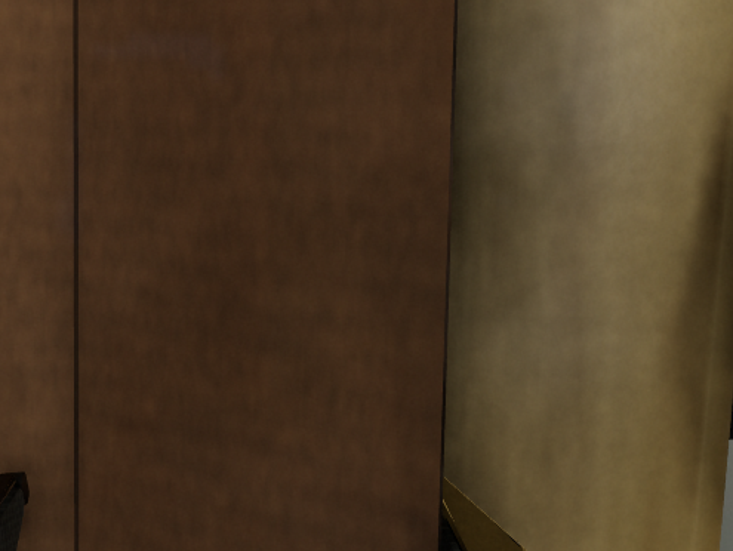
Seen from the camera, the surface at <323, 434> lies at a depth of 4.2 inches.
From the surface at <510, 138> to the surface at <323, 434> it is 2.2 inches.
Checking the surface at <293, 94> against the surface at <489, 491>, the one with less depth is the surface at <293, 94>.
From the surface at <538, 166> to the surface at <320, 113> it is 1.7 inches.
